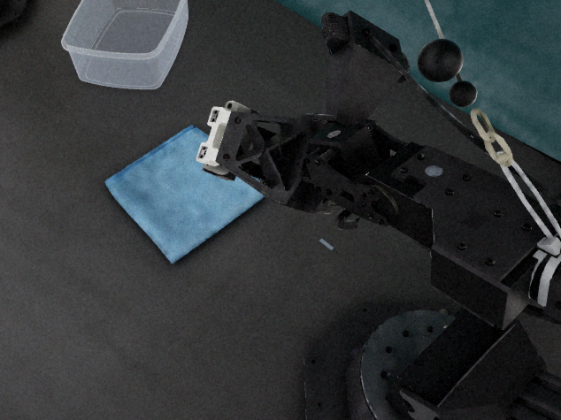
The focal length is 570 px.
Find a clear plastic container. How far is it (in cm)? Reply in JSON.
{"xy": [137, 6], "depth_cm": 97.2}
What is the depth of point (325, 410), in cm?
53.4
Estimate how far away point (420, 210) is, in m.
0.334
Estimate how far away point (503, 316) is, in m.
0.288
